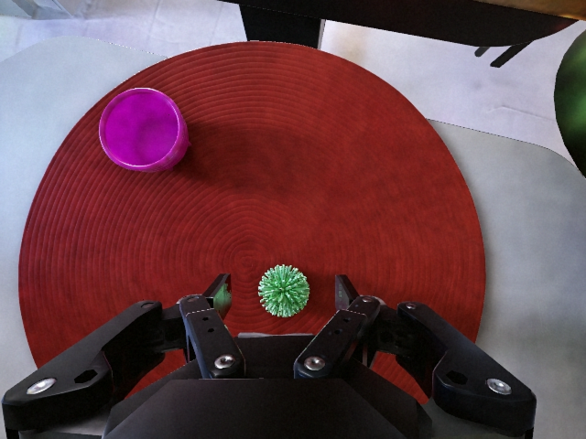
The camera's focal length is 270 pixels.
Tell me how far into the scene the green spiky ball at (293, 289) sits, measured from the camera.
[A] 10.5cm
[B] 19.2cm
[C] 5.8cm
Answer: [B]
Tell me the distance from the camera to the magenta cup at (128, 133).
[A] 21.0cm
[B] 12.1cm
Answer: [A]
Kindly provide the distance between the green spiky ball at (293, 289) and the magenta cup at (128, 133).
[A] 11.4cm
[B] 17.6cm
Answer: [B]
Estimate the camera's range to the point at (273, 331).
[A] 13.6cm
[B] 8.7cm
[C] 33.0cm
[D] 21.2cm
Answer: [D]
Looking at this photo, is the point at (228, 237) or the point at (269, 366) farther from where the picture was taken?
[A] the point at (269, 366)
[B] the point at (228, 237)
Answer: [B]
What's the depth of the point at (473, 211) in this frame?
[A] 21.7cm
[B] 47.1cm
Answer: [A]
